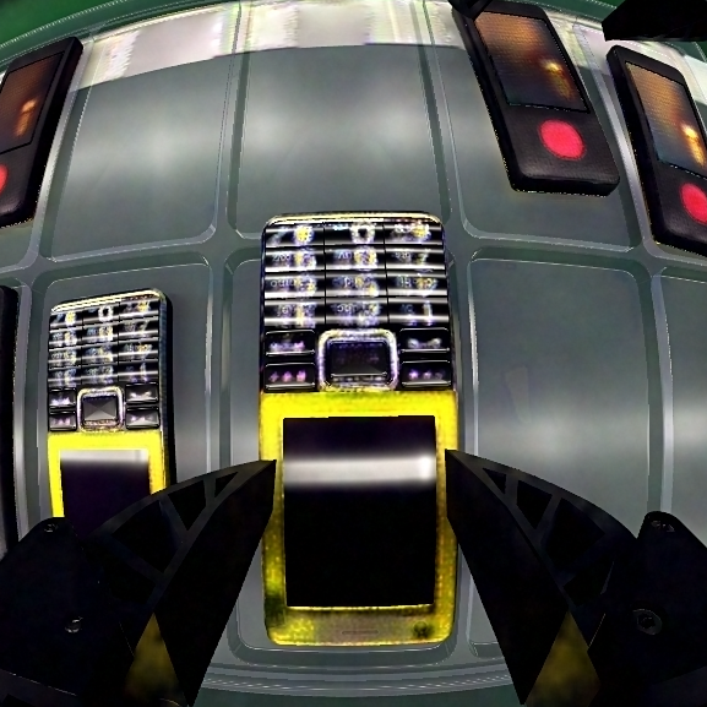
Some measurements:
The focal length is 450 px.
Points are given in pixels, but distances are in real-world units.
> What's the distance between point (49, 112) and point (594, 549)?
27.8 centimetres
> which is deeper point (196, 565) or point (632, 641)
Point (196, 565)
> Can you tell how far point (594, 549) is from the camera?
6.4 centimetres
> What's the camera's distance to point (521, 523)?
7.3 centimetres
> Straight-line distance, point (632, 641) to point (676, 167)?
22.8 centimetres
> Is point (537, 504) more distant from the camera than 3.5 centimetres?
Yes
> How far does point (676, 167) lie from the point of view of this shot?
17.2 centimetres
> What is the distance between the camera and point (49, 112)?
17.3 centimetres
